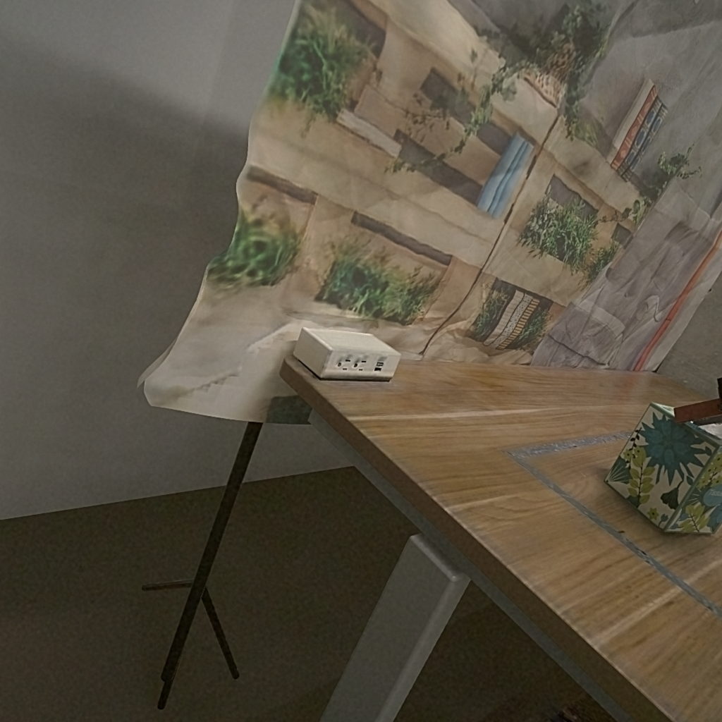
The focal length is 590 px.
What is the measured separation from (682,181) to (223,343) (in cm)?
116.5

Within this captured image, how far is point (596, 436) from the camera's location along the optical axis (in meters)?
1.018

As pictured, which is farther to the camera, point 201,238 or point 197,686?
point 201,238

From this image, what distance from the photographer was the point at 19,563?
140.5 centimetres

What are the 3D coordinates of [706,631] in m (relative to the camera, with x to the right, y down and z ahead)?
(0.335, 0.263, 0.575)

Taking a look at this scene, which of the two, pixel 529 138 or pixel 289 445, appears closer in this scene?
pixel 529 138

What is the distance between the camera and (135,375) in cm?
156.6

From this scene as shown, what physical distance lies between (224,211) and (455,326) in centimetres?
77.1

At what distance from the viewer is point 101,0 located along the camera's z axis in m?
1.140

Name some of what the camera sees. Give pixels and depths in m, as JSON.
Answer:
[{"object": "small white box", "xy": [350, 357], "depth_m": 0.800}]

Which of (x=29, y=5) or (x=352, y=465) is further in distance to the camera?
(x=352, y=465)

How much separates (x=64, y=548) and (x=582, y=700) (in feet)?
4.851

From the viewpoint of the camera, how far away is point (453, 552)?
613mm

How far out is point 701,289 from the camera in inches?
67.48

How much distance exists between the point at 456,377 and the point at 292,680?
87.3 centimetres

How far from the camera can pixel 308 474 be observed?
2.230 m

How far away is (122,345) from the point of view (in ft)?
4.923

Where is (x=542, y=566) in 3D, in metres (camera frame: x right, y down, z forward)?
(0.176, 0.199, 0.572)
